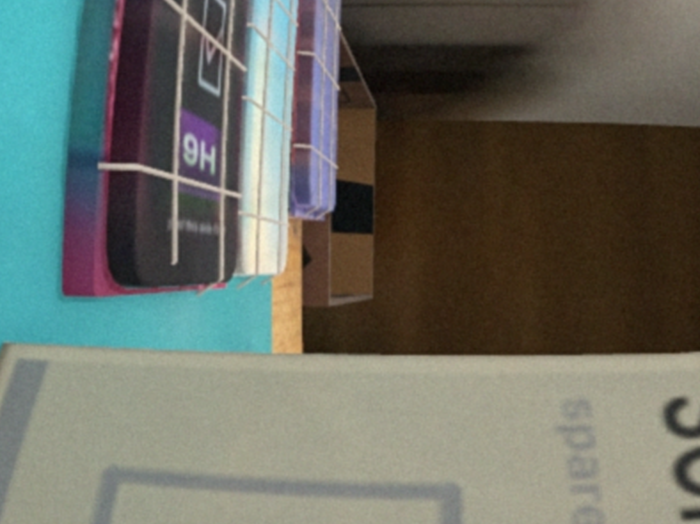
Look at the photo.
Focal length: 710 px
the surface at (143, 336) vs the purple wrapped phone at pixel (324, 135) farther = the purple wrapped phone at pixel (324, 135)
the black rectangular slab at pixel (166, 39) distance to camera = 17.1 centimetres
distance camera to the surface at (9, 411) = 12.0 centimetres
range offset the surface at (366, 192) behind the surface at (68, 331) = 57.8 centimetres
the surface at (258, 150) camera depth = 27.5 centimetres
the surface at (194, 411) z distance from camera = 11.7 centimetres
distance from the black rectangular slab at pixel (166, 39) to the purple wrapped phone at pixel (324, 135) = 21.7 centimetres
